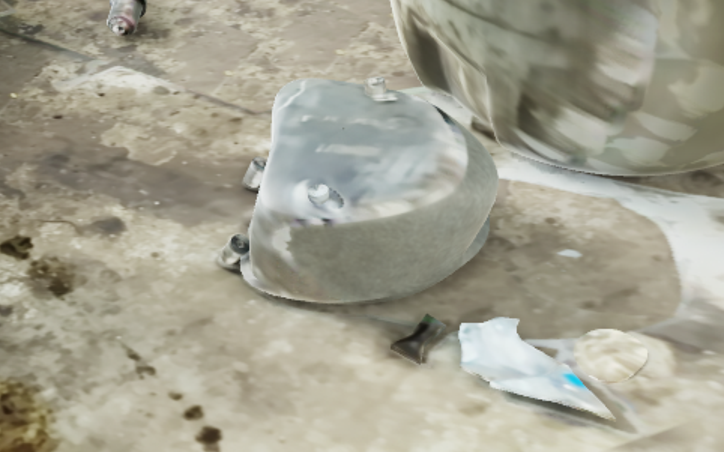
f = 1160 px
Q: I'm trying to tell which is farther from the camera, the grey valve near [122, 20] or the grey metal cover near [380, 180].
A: The farther one is the grey valve.
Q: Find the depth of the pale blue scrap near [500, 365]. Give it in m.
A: Roughly 0.718 m from the viewpoint.
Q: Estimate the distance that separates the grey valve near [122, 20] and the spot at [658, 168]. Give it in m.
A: 0.459 m or so.
